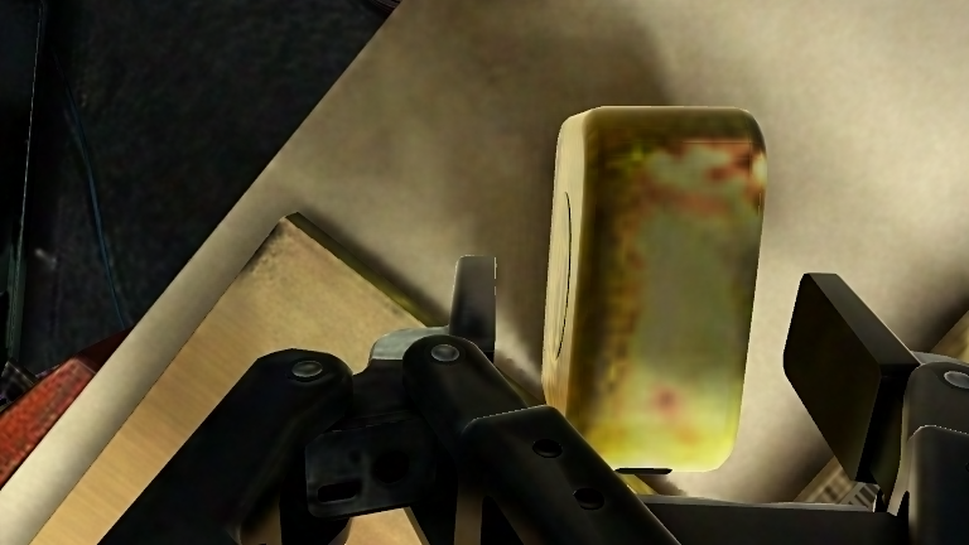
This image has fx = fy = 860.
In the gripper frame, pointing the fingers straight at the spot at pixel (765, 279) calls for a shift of 42 millimeters to the right and 19 millimeters down.
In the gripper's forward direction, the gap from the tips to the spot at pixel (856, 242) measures 53 millimeters.
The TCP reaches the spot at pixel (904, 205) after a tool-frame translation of 76 millimeters to the right, 0 millimeters up and 55 millimeters forward.
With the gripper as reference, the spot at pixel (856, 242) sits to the right.
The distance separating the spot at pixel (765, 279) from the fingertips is 68 millimeters.
